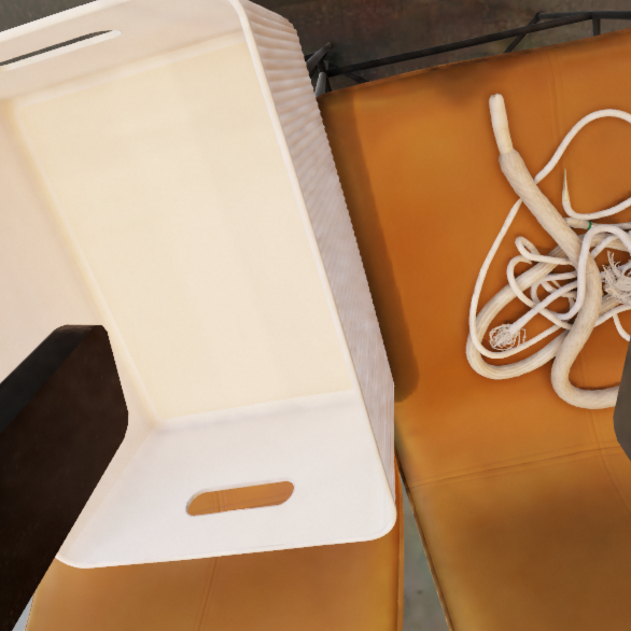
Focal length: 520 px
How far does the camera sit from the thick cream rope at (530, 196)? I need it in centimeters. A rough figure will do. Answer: It's about 44 cm away.
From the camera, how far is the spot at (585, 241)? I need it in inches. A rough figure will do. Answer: I'd say 18 in.
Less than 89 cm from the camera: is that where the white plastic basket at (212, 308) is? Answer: yep
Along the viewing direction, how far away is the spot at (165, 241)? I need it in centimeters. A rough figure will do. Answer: Maybe 50 cm.
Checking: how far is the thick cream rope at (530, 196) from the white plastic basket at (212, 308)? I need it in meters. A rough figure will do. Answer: Around 0.32 m.
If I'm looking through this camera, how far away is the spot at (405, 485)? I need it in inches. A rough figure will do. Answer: About 22 in.
